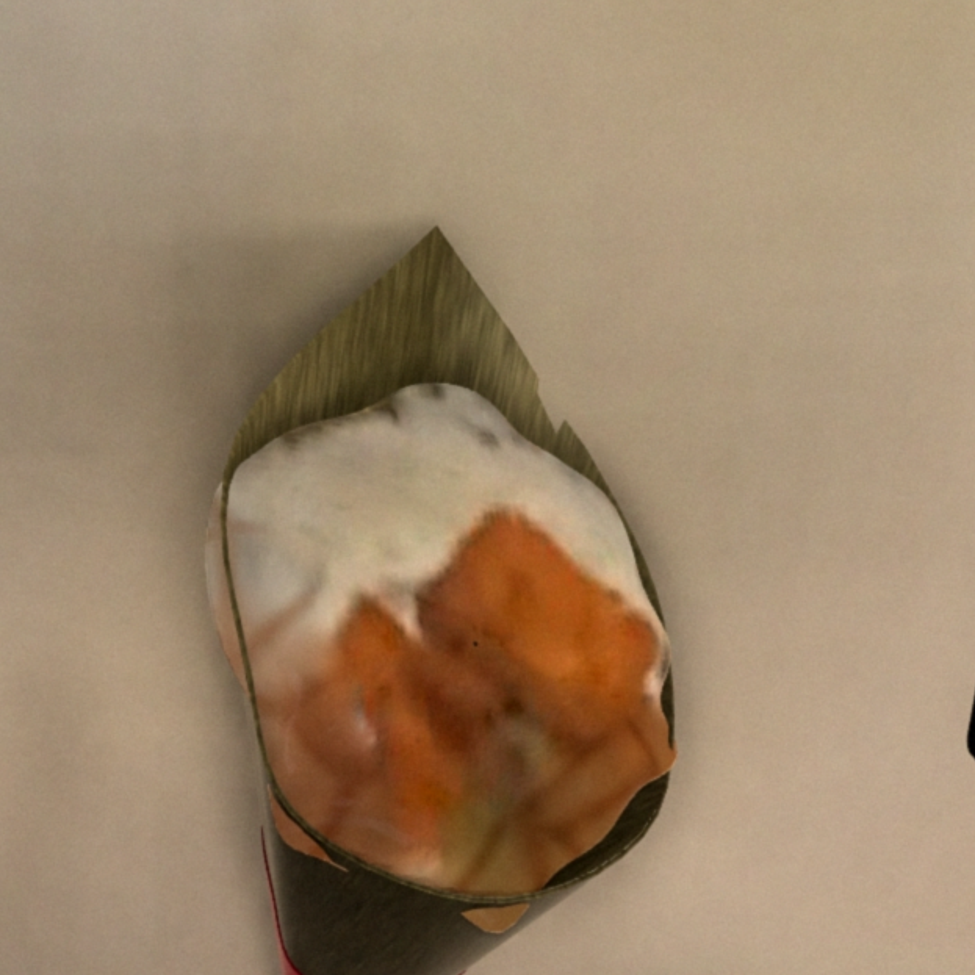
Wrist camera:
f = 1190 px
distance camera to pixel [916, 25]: 152 mm
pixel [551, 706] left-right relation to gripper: Right
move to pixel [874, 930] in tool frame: Right: 70 mm, down: 91 mm, forward: 89 mm
